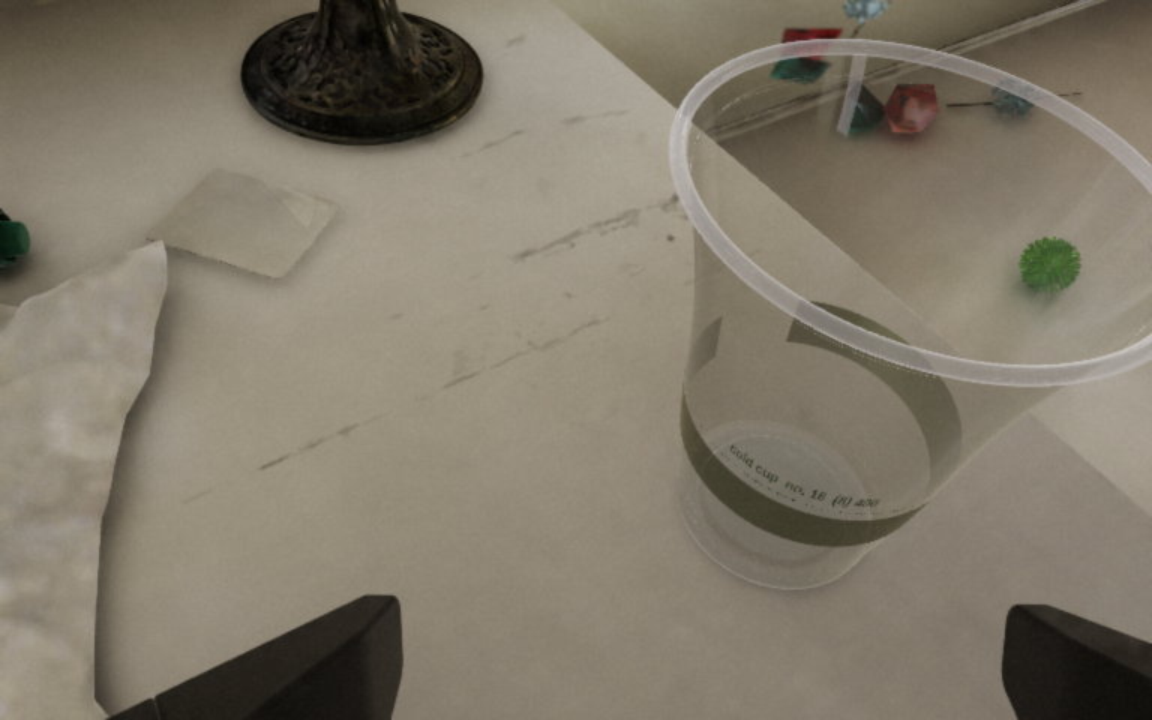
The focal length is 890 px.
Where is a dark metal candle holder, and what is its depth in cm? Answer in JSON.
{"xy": [342, 38], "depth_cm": 32.8}
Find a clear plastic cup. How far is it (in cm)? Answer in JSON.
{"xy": [945, 269], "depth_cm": 20.9}
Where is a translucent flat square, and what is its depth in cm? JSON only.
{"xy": [290, 221], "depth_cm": 29.4}
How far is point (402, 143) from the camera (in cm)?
33.1
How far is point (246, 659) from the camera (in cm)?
8.4
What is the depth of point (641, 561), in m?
0.23
